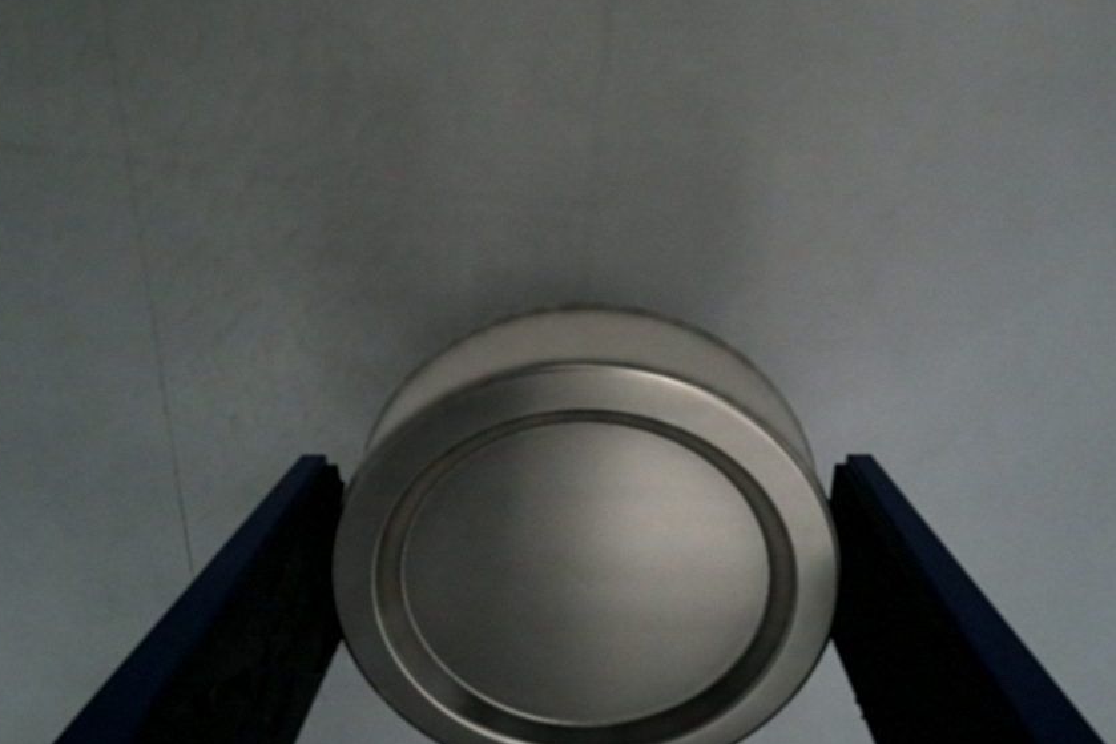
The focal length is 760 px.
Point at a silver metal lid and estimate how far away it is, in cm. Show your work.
Pixel: (572, 575)
Edge pixels: (339, 631), (814, 463)
Size in pixels = √((814 - 339)² + (631 - 463)²) = 504 px
True size ≈ 6.8 cm
Depth = focal length · true size / size in pixels = 760 · 6.8 / 504 = 10.3 cm
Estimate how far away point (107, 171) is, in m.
0.151
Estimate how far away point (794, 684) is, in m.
0.109
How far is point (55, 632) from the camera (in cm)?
20.0
